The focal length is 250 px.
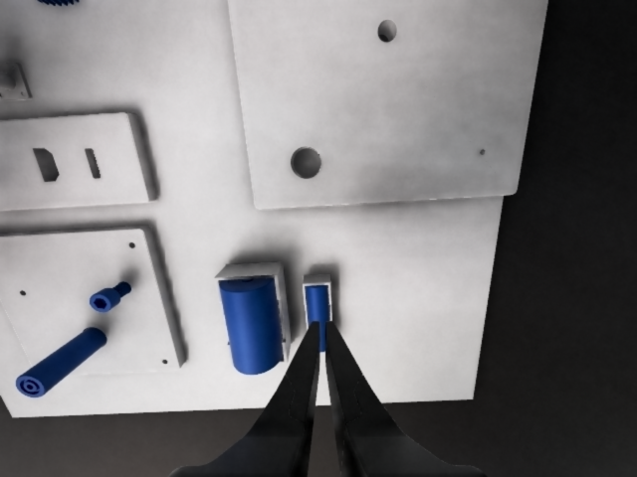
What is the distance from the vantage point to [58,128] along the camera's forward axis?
138 mm

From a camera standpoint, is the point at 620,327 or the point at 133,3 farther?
the point at 620,327

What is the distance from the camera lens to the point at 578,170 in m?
0.157

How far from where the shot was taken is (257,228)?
0.530 ft

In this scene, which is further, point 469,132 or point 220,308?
point 220,308

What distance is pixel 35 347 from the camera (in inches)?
7.06

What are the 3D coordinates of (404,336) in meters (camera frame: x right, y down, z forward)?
(0.064, 0.073, 0.184)

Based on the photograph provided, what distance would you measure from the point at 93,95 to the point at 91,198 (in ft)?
0.190

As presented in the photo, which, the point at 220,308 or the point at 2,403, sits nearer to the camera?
the point at 220,308

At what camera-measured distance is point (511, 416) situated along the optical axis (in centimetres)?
21.5

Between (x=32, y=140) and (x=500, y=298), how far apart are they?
31.5 centimetres

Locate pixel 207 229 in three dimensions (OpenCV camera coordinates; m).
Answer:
(-0.072, -0.006, 0.162)

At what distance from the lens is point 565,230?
0.552 ft

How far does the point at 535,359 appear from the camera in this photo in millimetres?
198

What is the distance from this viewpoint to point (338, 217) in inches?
6.27

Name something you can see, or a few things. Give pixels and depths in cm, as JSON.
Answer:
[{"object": "blue thick cylinder", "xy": [260, 321], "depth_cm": 14.5}, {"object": "blue small fastener", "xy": [109, 296], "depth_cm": 14.8}, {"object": "blue peg", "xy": [89, 343], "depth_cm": 16.5}]

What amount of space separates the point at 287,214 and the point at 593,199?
0.200m

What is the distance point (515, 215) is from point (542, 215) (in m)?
0.019
